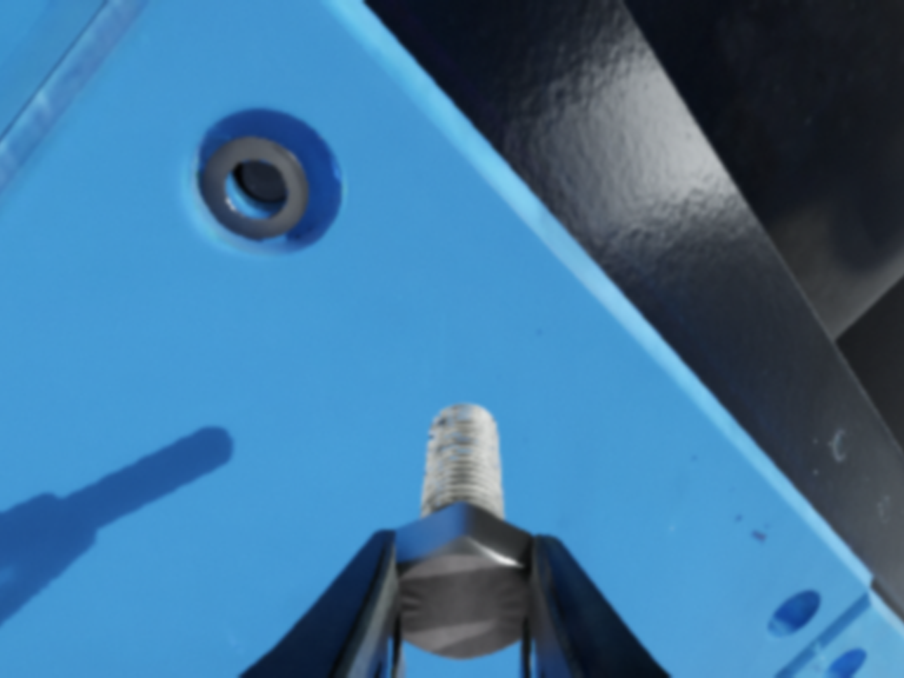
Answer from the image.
lens-to-gray washer distance: 16.2 cm.
the gray washer alignment move from the gripper's centerline: Left: 7.1 cm and up: 5.3 cm.
